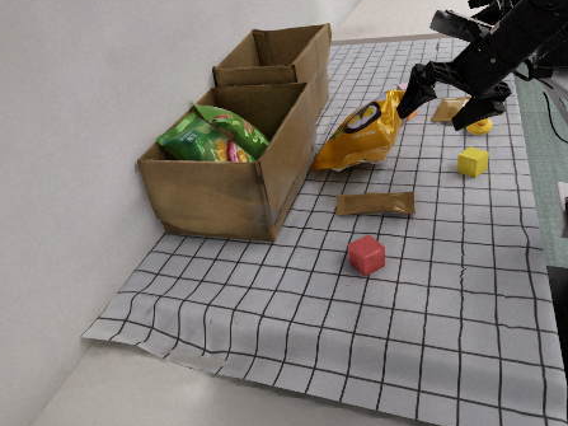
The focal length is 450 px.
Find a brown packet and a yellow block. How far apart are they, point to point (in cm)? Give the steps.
Brown packet: at (365, 201), depth ≈ 72.7 cm
Yellow block: at (469, 160), depth ≈ 75.3 cm
Offset across the image ≈ 19.4 cm
Depth offset = 75.3 - 72.7 = 2.6 cm
Total distance = √(offset across the image² + depth offset²) = √(19.4² + 2.6²) = 19.6 cm
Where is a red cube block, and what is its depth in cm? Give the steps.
Position in the image: (362, 252)
Edges: (359, 239), (374, 270)
Span in pixels = √((374 - 359)² + (270 - 239)²) = 34 px
Physical span ≈ 4.8 cm
Distance = focal length × physical span / span in pixels = 450 × 4.8 / 34 = 63.5 cm
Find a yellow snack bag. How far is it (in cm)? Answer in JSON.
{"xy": [348, 143], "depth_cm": 78.5}
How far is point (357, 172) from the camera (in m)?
0.84
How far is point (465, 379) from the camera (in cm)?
47.9
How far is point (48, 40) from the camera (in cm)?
53.8
